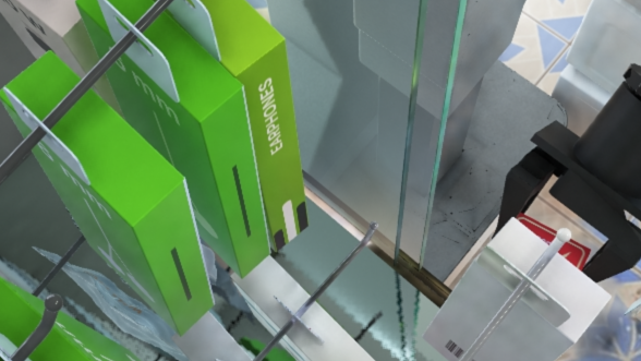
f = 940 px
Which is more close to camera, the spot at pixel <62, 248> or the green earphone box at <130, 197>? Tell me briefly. The green earphone box at <130, 197>, I think.
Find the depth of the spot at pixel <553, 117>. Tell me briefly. Looks like 70.4 in.
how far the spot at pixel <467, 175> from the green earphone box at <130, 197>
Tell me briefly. About 56.8 in, straight-line.
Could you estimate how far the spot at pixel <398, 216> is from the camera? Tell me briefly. Somewhere near 26.5 in.
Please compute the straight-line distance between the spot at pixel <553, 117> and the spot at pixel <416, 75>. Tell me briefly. Roughly 54.6 in in a straight line.
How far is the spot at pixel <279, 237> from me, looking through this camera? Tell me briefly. Somewhere near 21.7 in.
